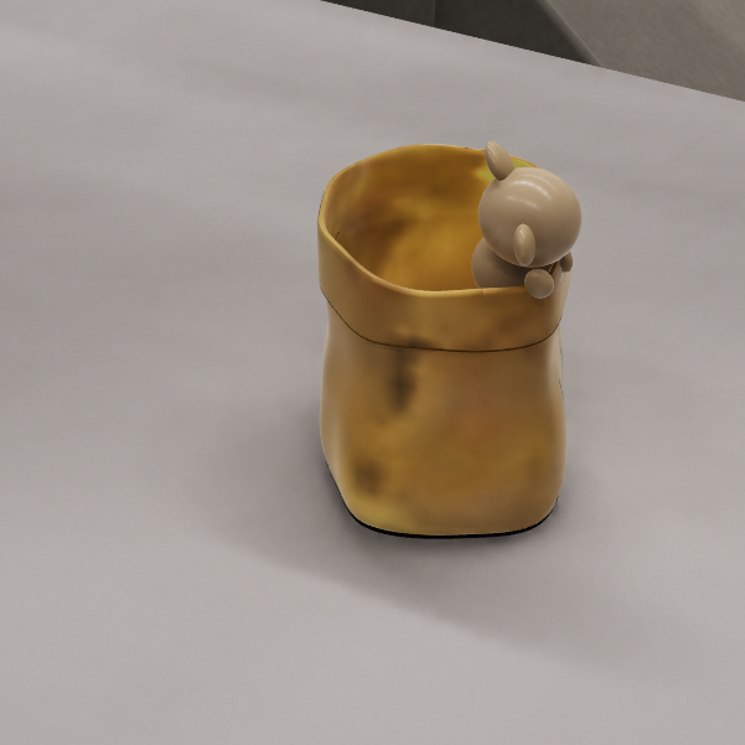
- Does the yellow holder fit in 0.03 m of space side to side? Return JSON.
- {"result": false}
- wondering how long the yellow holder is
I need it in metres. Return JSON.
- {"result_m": 0.111}
